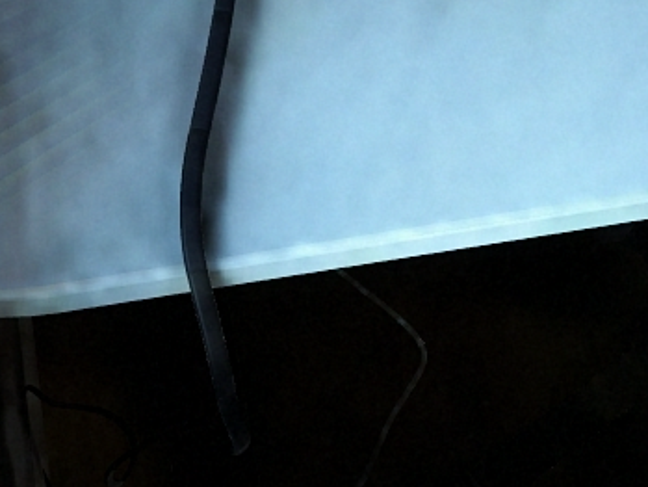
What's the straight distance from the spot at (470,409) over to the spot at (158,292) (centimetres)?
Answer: 79.0 centimetres
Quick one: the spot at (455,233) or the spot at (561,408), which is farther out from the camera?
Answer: the spot at (561,408)
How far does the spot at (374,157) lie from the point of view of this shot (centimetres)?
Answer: 28.6 centimetres
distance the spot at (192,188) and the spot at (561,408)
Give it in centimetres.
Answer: 73.5 centimetres
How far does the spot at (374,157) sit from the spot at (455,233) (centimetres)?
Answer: 3.0 centimetres
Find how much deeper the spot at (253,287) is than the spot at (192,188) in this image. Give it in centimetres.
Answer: 80.0 centimetres
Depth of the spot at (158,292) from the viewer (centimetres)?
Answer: 27.4 centimetres
